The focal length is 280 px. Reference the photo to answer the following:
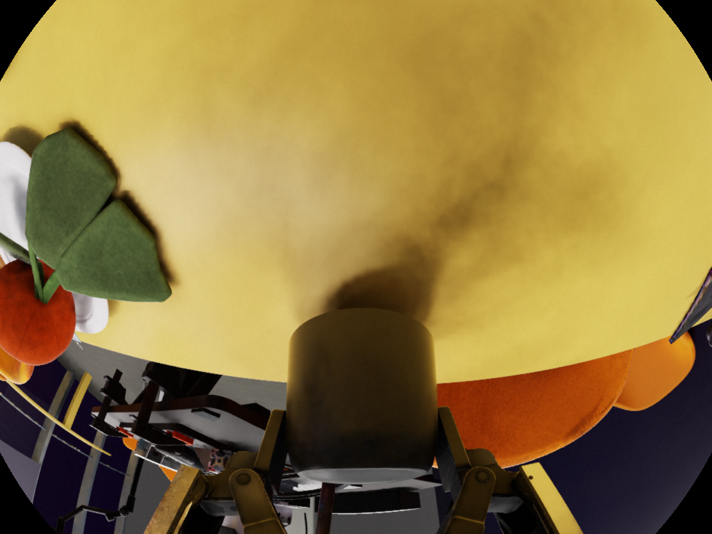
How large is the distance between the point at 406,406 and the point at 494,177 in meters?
0.102

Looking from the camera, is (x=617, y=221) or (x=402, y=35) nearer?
(x=402, y=35)

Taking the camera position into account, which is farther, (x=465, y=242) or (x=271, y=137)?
(x=465, y=242)

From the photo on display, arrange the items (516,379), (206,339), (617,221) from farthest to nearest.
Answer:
(516,379) > (206,339) > (617,221)

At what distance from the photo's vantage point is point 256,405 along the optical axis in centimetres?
34.8

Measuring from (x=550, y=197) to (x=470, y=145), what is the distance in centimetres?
5.5

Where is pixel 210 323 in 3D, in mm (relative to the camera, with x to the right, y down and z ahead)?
(-95, 37, 162)

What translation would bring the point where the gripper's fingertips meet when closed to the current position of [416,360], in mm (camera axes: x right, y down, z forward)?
(23, -33, -13)

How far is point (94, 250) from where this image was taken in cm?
9.9

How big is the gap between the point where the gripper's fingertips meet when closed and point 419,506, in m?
1.291

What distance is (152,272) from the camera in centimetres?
12.2

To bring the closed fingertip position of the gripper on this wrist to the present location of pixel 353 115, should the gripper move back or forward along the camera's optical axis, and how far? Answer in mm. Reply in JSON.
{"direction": "back", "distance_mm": 33}

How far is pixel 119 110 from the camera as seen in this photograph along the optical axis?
7.7 centimetres

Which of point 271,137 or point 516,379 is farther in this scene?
point 516,379

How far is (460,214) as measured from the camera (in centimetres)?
11.9

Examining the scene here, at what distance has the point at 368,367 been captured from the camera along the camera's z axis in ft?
0.337

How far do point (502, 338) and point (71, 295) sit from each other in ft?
1.088

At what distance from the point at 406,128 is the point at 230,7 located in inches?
3.30

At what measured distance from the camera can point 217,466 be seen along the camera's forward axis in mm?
311

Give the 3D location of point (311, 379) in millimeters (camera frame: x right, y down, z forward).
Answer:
(-18, 46, 105)

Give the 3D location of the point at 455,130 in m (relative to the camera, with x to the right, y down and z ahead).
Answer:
(0.039, -0.054, 0.095)

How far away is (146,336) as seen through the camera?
0.571ft

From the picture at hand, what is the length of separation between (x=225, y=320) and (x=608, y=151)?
245 mm

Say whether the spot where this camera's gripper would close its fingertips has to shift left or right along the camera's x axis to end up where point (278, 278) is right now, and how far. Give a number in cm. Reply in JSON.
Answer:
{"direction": "left", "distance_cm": 4.3}

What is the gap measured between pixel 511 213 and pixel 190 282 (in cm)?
17.6

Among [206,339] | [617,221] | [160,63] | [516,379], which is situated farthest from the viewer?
[516,379]

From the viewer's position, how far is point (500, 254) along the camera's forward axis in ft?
0.439
